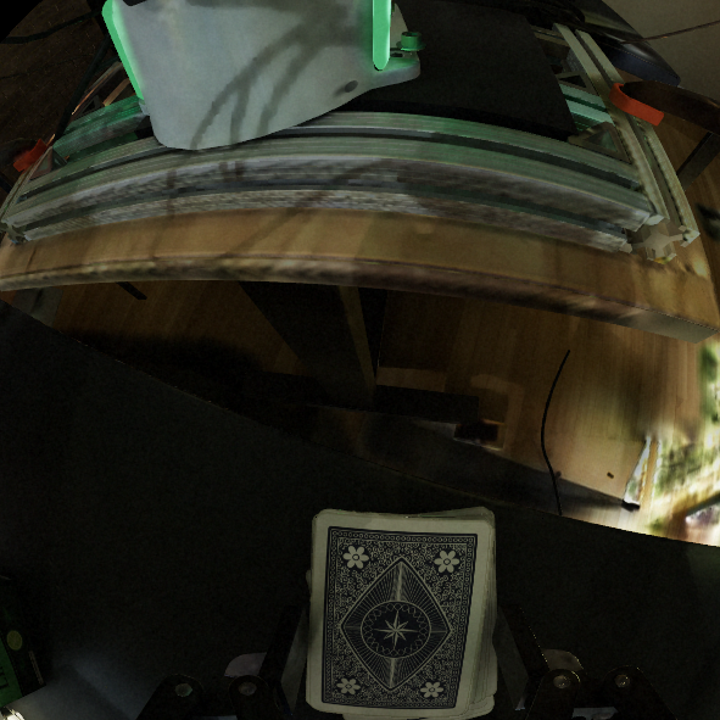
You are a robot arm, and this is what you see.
> I want to know how far the surface at (x=397, y=626) is from the camera.
Roughly 10.2 centimeters from the viewpoint.
> Which is closest to the camera between the surface at (x=440, y=573) and the surface at (x=289, y=106)?
That would be the surface at (x=440, y=573).
> Find the distance between the surface at (x=117, y=506) and the surface at (x=289, y=106).
Straight line: 24.9 centimeters.
> I want to know how far the surface at (x=232, y=526) is from the camera.
17.5 centimeters, roughly.
> From this vantage point, how far off is the surface at (x=65, y=429)?
Depth: 20.2 centimeters.
> Could you check if the surface at (x=117, y=506) is closer to the camera than 40 centimeters? Yes or no?
Yes.
